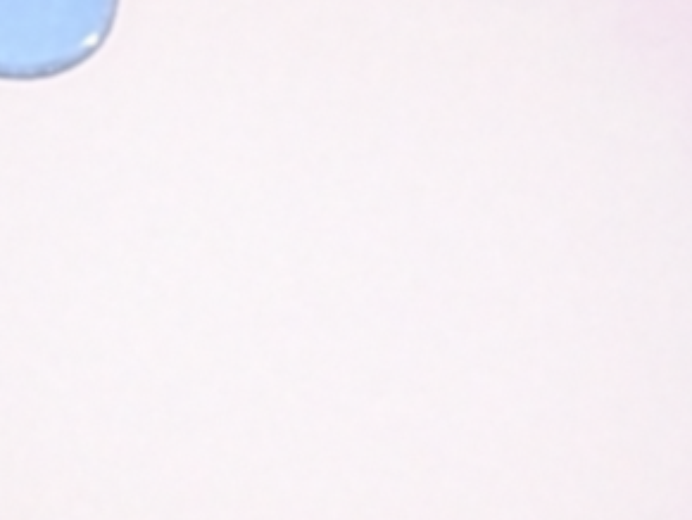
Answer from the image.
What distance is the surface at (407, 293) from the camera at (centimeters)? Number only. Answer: 6.3
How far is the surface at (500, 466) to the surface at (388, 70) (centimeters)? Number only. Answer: 1.8
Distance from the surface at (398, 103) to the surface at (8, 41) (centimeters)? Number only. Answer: 1.6
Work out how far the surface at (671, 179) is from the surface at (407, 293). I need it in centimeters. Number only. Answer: 1.2
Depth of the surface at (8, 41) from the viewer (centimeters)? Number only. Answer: 6.7
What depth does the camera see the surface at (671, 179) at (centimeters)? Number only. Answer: 6.7
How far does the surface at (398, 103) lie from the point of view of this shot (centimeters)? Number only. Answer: 6.8
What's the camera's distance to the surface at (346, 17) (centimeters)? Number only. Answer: 6.9
